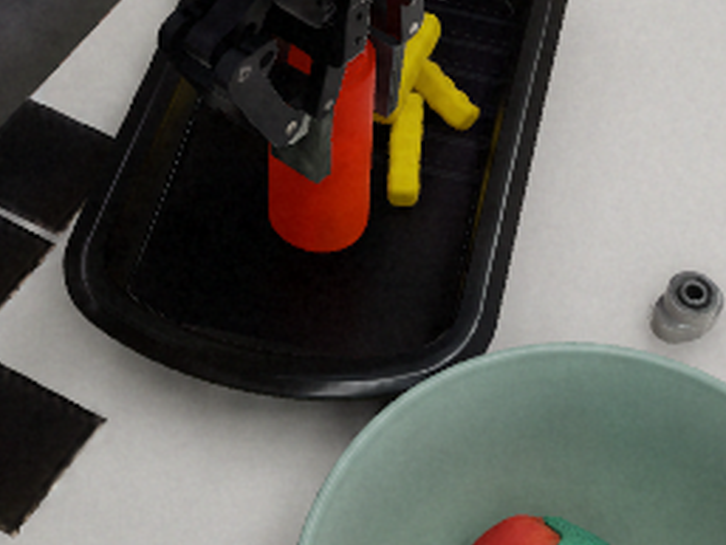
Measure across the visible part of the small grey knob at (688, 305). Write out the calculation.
Physical size ≈ 2.9 cm
Edges: (658, 337), (712, 282)
Size in the image = sqrt((712 - 658)^2 + (337 - 282)^2) = 77 px
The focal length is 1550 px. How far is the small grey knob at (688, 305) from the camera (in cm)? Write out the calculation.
Depth = focal length * physical size / size in the image = 1550 * 2.9 / 77 = 58.4 cm
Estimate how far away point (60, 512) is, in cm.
51.0
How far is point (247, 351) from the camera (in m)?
0.523
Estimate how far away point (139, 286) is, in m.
0.568
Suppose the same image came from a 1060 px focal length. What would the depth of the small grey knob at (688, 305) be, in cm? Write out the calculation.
Depth = focal length * physical size / size in the image = 1060 * 2.9 / 77 = 39.9 cm
